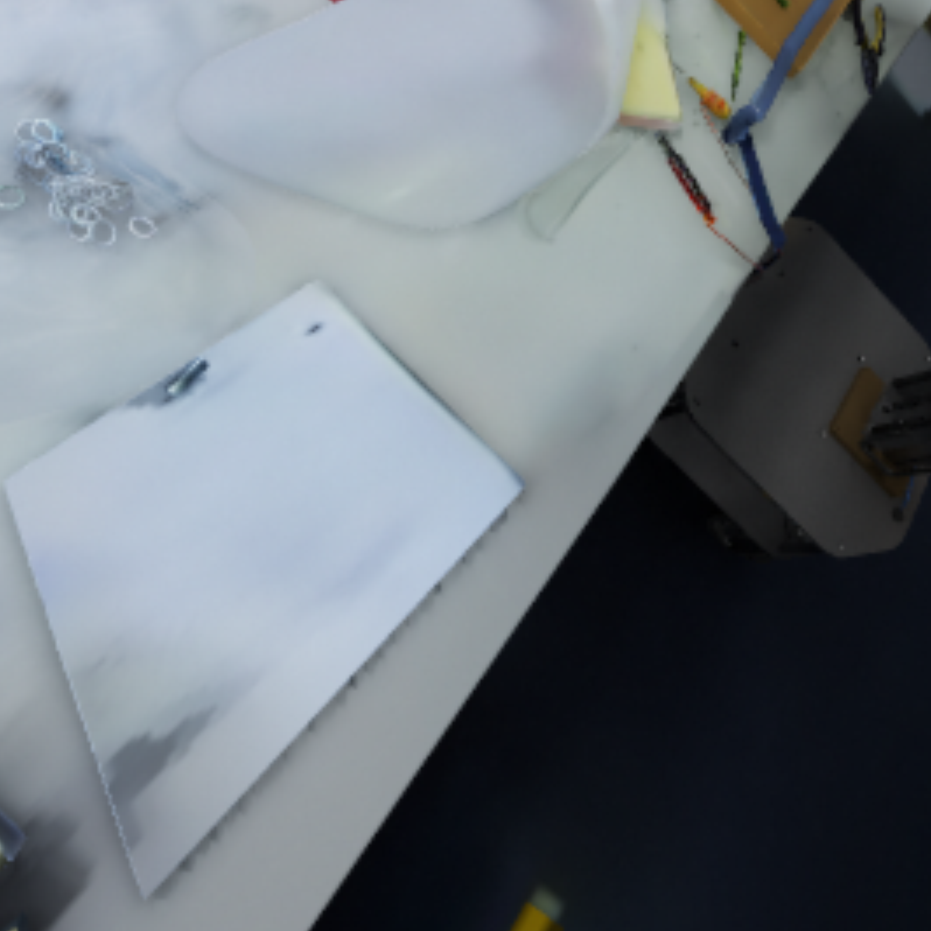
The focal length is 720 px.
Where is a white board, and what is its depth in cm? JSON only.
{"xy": [344, 495], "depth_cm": 51.4}
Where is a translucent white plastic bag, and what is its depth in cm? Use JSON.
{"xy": [383, 124], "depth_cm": 57.0}
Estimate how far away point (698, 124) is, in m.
0.783
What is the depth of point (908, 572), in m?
1.840
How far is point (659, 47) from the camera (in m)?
0.759
